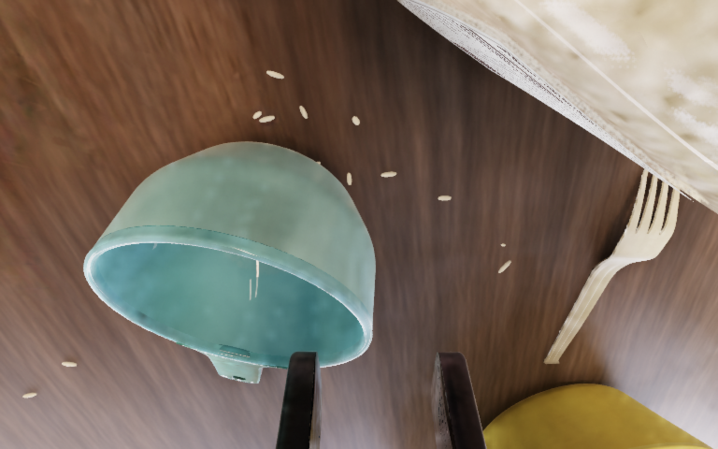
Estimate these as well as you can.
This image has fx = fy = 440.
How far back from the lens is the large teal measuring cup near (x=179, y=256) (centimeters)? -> About 17.5 cm
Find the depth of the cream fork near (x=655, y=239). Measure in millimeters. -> About 220 mm
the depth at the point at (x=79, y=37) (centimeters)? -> About 14.2 cm
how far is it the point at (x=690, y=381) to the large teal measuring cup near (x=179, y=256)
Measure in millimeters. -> About 374 mm
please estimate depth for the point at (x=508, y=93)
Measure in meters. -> About 0.177 m
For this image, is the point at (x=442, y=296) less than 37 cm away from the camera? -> Yes
